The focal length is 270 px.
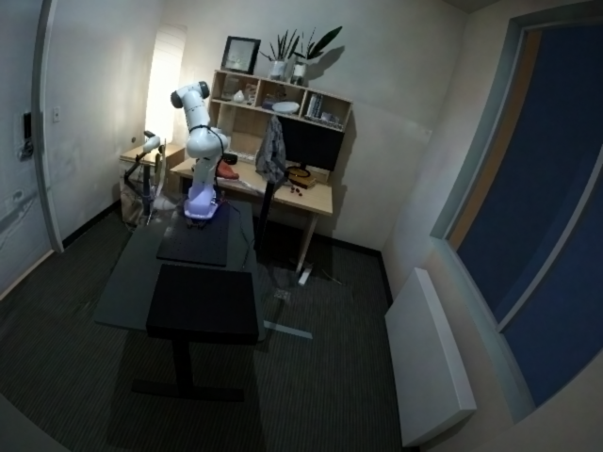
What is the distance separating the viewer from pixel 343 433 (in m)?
1.23

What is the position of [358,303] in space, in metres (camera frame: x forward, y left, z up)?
(2.252, -0.488, -0.666)

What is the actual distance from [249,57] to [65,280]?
230.6 centimetres

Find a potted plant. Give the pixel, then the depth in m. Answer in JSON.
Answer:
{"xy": [281, 68], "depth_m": 1.954}

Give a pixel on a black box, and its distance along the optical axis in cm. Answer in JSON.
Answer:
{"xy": [192, 300], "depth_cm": 82.0}

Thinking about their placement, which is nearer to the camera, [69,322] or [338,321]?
[69,322]

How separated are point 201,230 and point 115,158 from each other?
69.38 inches

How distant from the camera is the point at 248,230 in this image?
1.41 m

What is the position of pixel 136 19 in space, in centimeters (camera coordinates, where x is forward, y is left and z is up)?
(162.8, 147.0, 183.8)

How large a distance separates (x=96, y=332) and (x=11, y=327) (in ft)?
2.29

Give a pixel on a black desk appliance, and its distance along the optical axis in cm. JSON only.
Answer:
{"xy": [303, 146], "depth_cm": 207.0}

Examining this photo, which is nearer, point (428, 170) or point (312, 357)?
point (312, 357)

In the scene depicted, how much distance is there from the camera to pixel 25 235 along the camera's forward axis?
1.34 metres

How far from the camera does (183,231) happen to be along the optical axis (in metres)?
1.22

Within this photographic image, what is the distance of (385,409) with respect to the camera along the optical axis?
1.41 m

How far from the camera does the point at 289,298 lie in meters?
2.11

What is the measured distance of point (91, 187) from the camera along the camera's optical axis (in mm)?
1961

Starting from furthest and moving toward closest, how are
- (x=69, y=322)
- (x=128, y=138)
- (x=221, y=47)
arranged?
(x=128, y=138)
(x=221, y=47)
(x=69, y=322)

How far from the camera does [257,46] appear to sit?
6.234 feet

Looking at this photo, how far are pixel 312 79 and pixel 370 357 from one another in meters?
2.31
